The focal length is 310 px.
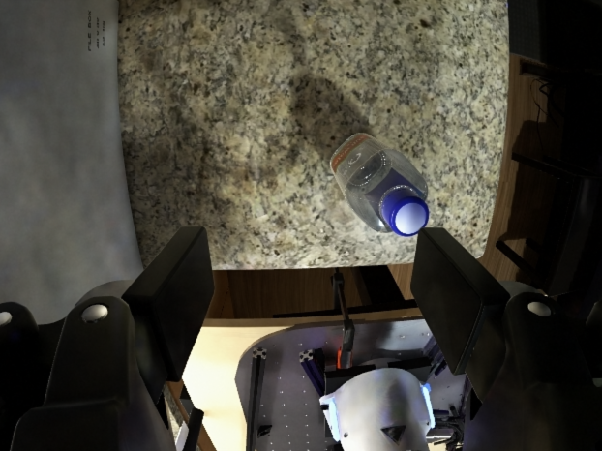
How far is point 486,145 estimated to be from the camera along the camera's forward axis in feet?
1.19

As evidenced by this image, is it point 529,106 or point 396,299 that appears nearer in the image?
point 396,299

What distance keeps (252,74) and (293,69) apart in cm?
4.7

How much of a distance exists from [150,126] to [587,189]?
1364 mm

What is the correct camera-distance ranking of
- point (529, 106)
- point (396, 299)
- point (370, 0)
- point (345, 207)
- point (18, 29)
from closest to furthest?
point (18, 29)
point (370, 0)
point (345, 207)
point (396, 299)
point (529, 106)

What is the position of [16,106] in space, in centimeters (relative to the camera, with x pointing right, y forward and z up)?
(-21.1, 15.4, 8.8)

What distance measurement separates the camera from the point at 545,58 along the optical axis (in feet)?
3.53

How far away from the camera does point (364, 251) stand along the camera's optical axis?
419 mm

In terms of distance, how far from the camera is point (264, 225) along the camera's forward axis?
40.1 centimetres

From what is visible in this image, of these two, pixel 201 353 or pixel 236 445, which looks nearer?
pixel 201 353

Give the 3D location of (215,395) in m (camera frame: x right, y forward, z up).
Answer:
(-0.160, 0.513, -0.316)

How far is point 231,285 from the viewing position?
1.53 metres

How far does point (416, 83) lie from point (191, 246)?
0.35 meters

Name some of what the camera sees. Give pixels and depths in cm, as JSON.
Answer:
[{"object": "bottle", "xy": [362, 175], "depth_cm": 24.2}]

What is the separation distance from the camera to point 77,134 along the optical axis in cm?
24.2

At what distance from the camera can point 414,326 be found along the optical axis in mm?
443

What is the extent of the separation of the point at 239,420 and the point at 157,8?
708 millimetres

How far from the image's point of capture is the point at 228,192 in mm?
381
